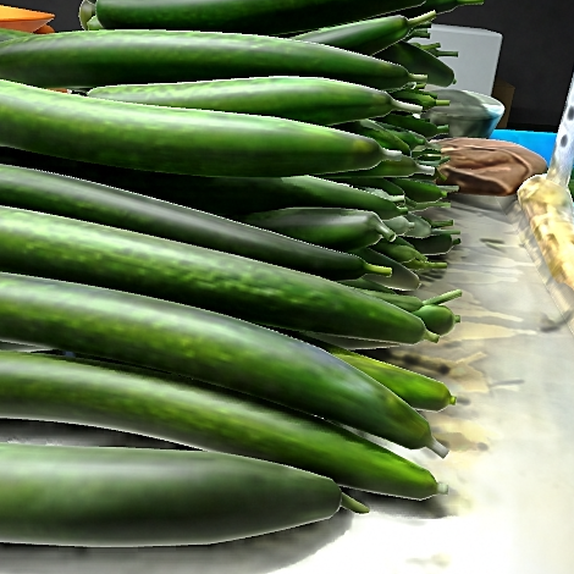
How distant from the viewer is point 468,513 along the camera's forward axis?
227 millimetres

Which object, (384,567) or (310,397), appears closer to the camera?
(384,567)

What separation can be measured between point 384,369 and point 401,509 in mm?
67

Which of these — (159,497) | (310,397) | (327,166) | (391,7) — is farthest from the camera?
(391,7)

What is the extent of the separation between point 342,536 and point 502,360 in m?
0.17

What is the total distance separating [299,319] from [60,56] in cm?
25.0

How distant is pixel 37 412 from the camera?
26.7 centimetres

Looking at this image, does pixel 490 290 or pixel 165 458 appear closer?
pixel 165 458

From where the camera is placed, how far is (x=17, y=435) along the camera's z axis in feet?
0.90

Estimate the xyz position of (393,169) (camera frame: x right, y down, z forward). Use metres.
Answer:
(0.065, -0.070, 0.334)

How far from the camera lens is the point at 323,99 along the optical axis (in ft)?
1.12

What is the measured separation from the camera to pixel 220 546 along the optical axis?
21.5 centimetres

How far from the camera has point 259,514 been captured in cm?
20.3

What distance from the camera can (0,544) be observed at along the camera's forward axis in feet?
0.72

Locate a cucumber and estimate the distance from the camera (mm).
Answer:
(64, 513), 198 mm

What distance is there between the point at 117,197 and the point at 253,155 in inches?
3.02

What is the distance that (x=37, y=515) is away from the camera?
198mm

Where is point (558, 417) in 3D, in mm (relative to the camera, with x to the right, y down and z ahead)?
(152, 72, 285)
